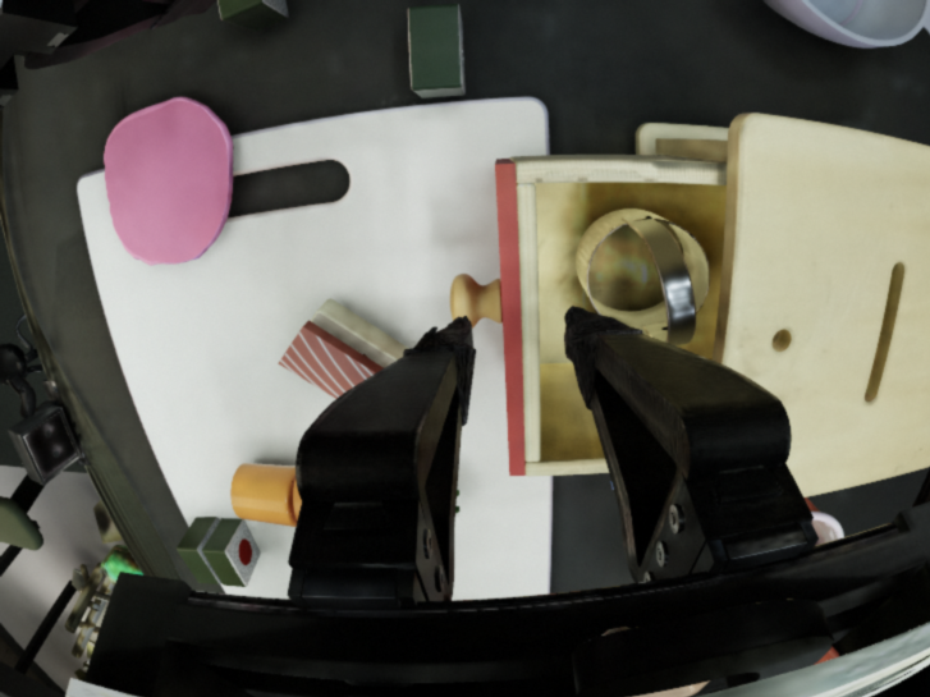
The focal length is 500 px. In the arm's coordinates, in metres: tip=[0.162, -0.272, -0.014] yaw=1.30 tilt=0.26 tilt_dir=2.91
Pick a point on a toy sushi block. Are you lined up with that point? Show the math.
Toy sushi block: at (366, 344)
Where the gripper would land: (513, 308)
Offset right in the picture ≈ -0.069 m
Offset up in the picture ≈ -0.038 m
Picture right, in the arm's axes = (cos(yaw), sin(yaw)) = (cos(1.30), sin(1.30)) = (0.267, 0.964)
Picture up, in the arm's axes = (-sin(yaw), cos(yaw)) = (-0.964, 0.267)
Move = offset right × picture right + offset up × picture up = -0.069 × (0.267, 0.964) + (-0.038) × (-0.964, 0.267) = (0.018, -0.077) m
Goal = tip + move = (0.162, -0.272) + (0.018, -0.077) = (0.180, -0.349) m
Length of the move = √(0.018² + (-0.077)²) = 0.079 m
Lined up (within 0.02 m)? 0.079 ≥ 0.02, so no
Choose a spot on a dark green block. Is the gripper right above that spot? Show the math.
Dark green block: at (430, 50)
Where the gripper would land: (513, 308)
Offset right in the picture ≈ -0.025 m
Offset up in the picture ≈ 0.094 m
Picture right, in the arm's axes = (cos(yaw), sin(yaw)) = (cos(1.30), sin(1.30)) = (0.267, 0.964)
Picture up, in the arm's axes = (-sin(yaw), cos(yaw)) = (-0.964, 0.267)
Move = offset right × picture right + offset up × picture up = -0.025 × (0.267, 0.964) + 0.094 × (-0.964, 0.267) = (-0.097, 0.001) m
Goal = tip + move = (0.162, -0.272) + (-0.097, 0.001) = (0.065, -0.271) m
Length of the move = √((-0.097)² + 0.001²) = 0.097 m
Lined up (within 0.02 m)? 0.097 ≥ 0.02, so no
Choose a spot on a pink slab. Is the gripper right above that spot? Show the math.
Pink slab: at (174, 212)
Where the gripper would land: (513, 308)
Offset right in the picture ≈ -0.171 m
Offset up in the picture ≈ 0.041 m
Picture right, in the arm's axes = (cos(yaw), sin(yaw)) = (cos(1.30), sin(1.30)) = (0.267, 0.964)
Picture up, in the arm's axes = (-sin(yaw), cos(yaw)) = (-0.964, 0.267)
Move = offset right × picture right + offset up × picture up = -0.171 × (0.267, 0.964) + 0.041 × (-0.964, 0.267) = (-0.085, -0.154) m
Goal = tip + move = (0.162, -0.272) + (-0.085, -0.154) = (0.077, -0.426) m
Length of the move = √((-0.085)² + (-0.154)²) = 0.176 m
Lined up (within 0.02 m)? 0.176 ≥ 0.02, so no
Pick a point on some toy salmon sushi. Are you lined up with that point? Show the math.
Toy salmon sushi: at (307, 352)
Where the gripper would land: (513, 308)
Offset right in the picture ≈ -0.096 m
Offset up in the picture ≈ -0.035 m
Picture right, in the arm's axes = (cos(yaw), sin(yaw)) = (cos(1.30), sin(1.30)) = (0.267, 0.964)
Picture up, in the arm's axes = (-sin(yaw), cos(yaw)) = (-0.964, 0.267)
Move = offset right × picture right + offset up × picture up = -0.096 × (0.267, 0.964) + (-0.035) × (-0.964, 0.267) = (0.008, -0.102) m
Goal = tip + move = (0.162, -0.272) + (0.008, -0.102) = (0.170, -0.374) m
Length of the move = √(0.008² + (-0.102)²) = 0.102 m
Lined up (within 0.02 m)? 0.102 ≥ 0.02, so no
